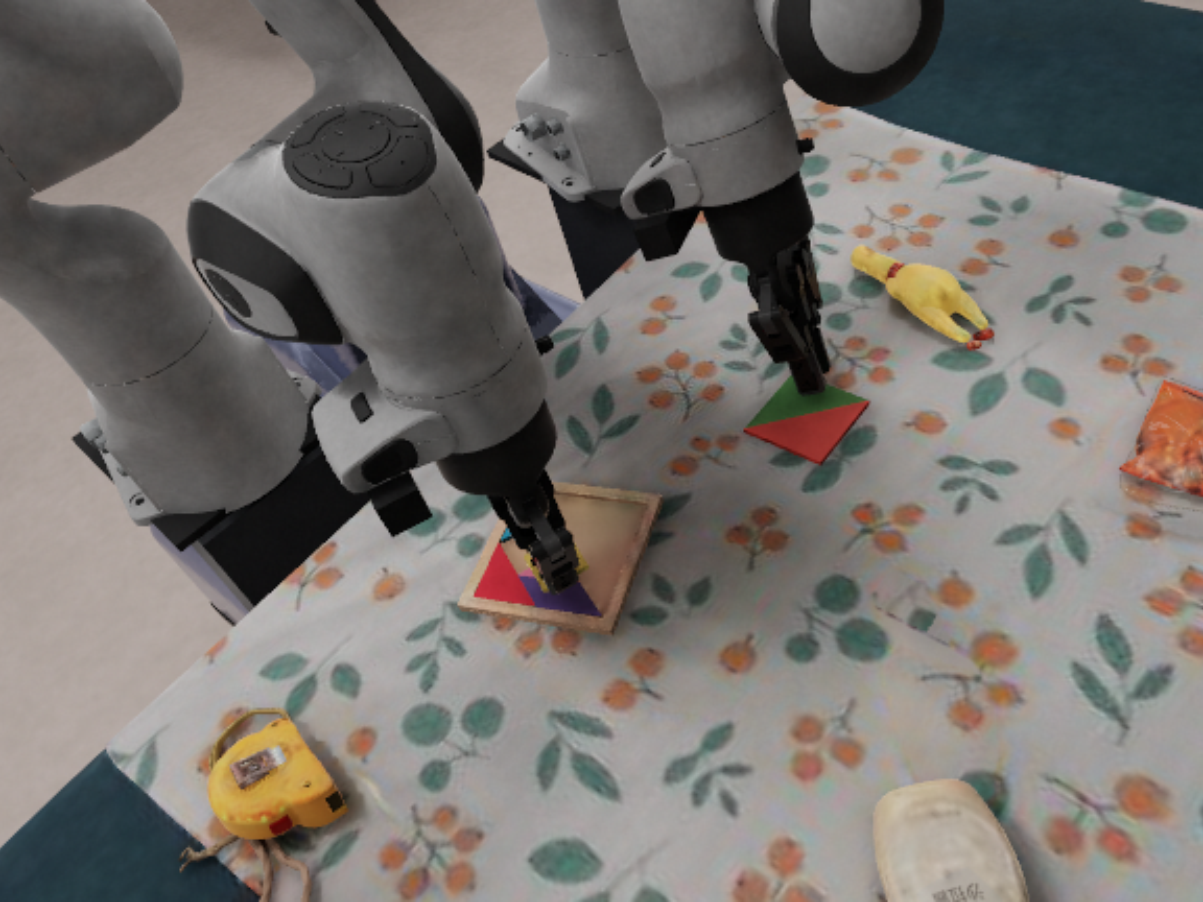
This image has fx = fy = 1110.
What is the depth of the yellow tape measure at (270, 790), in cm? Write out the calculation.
True size ≈ 6.9 cm
Opposite edges: (242, 738), (291, 828)
Size in pixels = √((291 − 242)² + (828 − 738)²) = 102 px
Depth = focal length × true size / size in pixels = 1110 × 6.9 / 102 = 75.1 cm
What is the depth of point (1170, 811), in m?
0.624
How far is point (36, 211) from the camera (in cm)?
75.7
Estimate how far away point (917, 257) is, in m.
0.968
